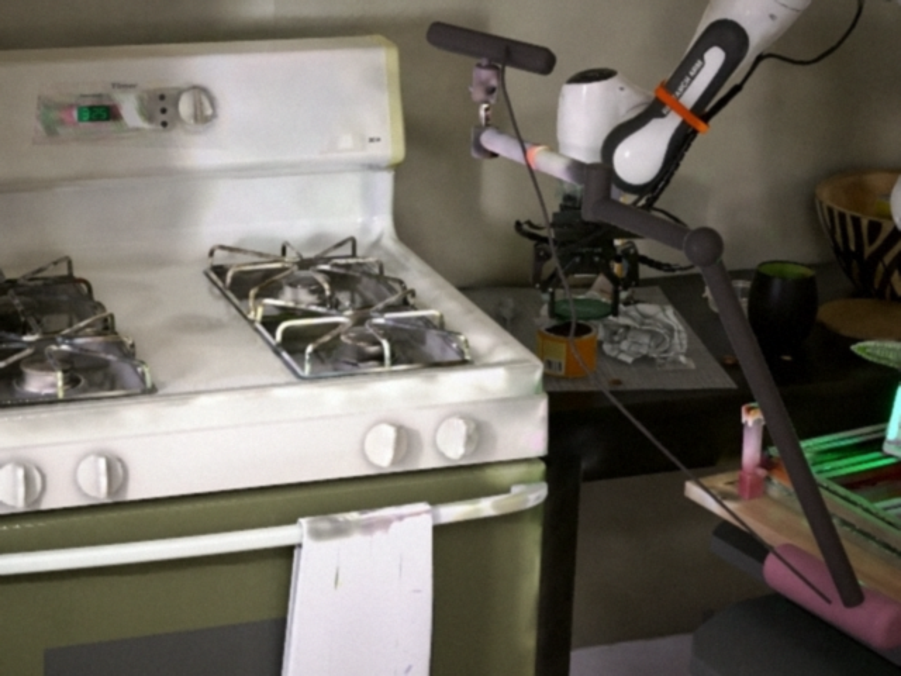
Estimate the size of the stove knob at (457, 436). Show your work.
Real size ≈ 5.2 cm
Edges: (442, 452), (473, 421)
Size in the image = sqrt((473 - 442)^2 + (452 - 421)^2) = 44 px
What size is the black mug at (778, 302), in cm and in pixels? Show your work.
Real size ≈ 10.3 cm
Edges: (747, 302), (818, 302)
Size in the image = 818 - 747 = 71 px
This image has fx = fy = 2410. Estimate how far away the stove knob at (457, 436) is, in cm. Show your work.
Distance from the camera = focal length * real size / size in the image = 2410 * 5.2 / 44 = 284.8 cm
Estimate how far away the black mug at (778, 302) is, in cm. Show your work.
Distance from the camera = focal length * real size / size in the image = 2410 * 10.3 / 71 = 349.6 cm
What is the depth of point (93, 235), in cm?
323.4
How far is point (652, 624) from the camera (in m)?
4.04
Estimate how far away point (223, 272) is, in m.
3.22
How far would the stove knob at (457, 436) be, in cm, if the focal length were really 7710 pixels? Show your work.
Distance from the camera = focal length * real size / size in the image = 7710 * 5.2 / 44 = 911.2 cm
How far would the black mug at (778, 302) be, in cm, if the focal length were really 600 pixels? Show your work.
Distance from the camera = focal length * real size / size in the image = 600 * 10.3 / 71 = 87.0 cm
